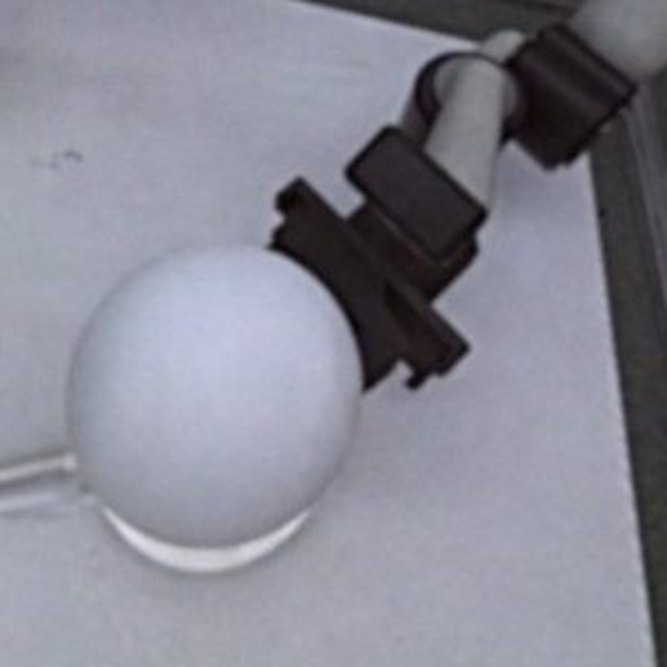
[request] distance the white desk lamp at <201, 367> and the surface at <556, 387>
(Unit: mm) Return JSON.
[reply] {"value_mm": 304}
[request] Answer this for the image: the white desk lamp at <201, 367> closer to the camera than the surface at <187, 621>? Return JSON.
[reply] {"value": true}
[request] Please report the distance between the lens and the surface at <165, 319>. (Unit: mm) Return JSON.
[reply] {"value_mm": 145}
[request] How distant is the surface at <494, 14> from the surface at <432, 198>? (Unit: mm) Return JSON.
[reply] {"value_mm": 1474}
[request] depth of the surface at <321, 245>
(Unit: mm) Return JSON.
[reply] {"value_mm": 239}
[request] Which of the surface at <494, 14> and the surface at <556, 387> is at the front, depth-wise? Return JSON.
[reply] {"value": "surface at <556, 387>"}
